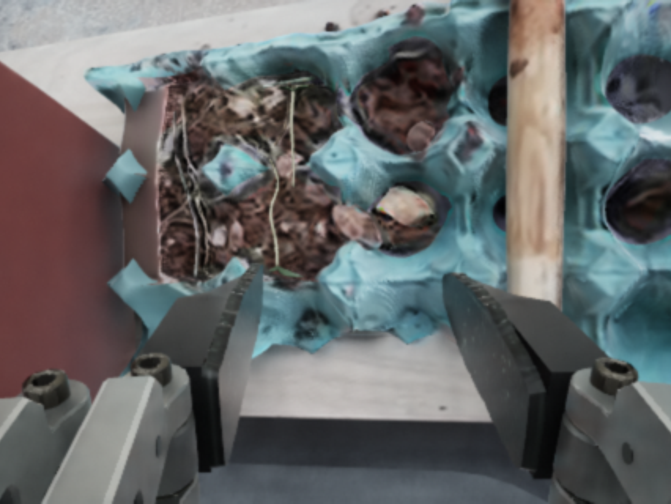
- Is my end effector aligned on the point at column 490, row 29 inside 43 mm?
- nope
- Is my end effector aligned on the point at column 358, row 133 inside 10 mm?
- nope
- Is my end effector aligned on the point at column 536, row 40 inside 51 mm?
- nope
